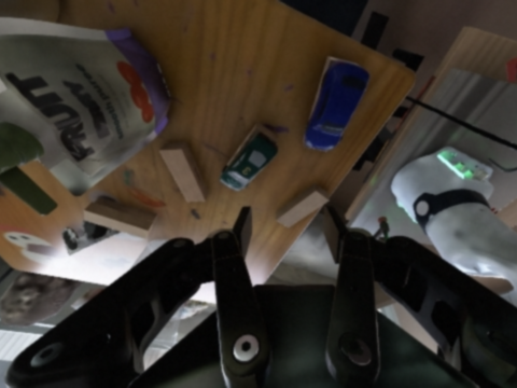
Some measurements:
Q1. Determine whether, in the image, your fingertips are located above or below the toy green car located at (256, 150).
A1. below

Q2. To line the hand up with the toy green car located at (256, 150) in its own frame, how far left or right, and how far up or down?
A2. left by 0.027 metres, then up by 0.040 metres

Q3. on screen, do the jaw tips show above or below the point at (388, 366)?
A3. above

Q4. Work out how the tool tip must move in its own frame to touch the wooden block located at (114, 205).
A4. left by 0.235 metres, then down by 0.044 metres, then forward by 0.121 metres

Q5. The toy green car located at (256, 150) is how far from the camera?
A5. 0.183 metres

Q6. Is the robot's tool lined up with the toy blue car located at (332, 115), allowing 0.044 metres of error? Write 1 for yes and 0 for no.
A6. 0

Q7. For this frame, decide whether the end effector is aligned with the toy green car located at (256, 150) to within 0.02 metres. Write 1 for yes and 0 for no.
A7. 0

